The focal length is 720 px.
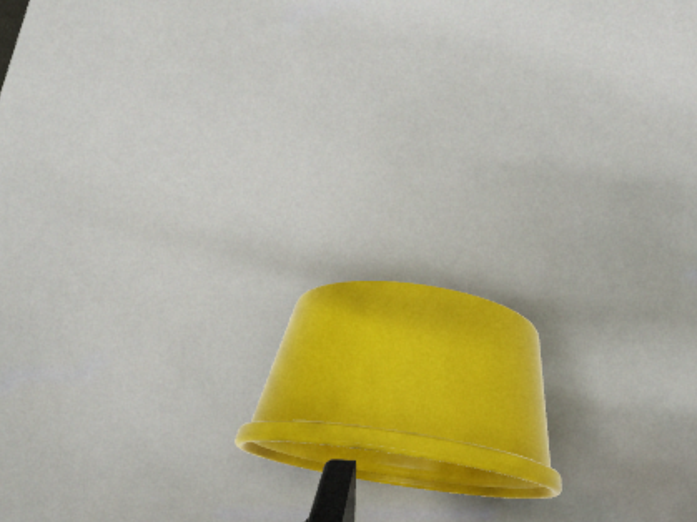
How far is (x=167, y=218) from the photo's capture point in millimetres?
259

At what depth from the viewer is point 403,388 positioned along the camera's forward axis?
16.3 centimetres

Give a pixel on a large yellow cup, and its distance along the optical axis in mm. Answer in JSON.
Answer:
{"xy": [341, 373], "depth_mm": 169}

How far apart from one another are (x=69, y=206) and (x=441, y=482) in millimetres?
161

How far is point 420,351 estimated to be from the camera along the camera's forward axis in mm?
168

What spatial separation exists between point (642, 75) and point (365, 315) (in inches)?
5.75

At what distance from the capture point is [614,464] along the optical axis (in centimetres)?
23.0

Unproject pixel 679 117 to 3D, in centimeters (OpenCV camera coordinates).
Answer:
(11.4, -5.0, 24.6)

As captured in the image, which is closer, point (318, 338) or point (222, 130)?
point (318, 338)

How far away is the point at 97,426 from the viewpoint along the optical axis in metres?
0.25

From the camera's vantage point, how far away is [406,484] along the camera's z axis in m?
0.23

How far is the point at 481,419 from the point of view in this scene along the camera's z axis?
16.4 cm

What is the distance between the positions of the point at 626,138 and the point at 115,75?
0.18 meters

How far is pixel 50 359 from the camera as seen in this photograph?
10.04 inches

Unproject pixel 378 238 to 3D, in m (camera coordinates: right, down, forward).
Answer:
(0.010, -0.008, 0.250)

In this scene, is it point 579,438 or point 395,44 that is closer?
point 579,438

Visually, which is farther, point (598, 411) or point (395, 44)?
point (395, 44)

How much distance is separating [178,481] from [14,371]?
70mm
